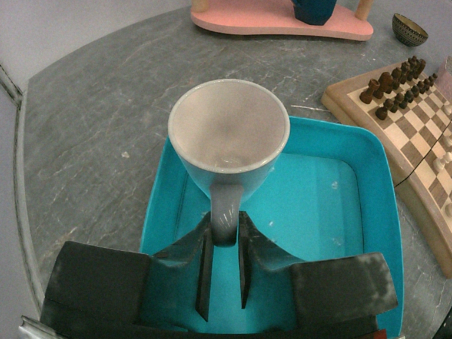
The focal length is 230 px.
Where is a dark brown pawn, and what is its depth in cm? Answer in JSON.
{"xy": [381, 113], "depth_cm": 21.6}
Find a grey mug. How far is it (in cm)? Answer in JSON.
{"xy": [241, 122], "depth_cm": 17.1}
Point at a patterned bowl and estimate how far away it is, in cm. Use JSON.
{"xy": [406, 33], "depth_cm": 35.5}
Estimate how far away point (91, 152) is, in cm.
22.8
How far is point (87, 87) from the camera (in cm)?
28.2
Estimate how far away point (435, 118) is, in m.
0.232
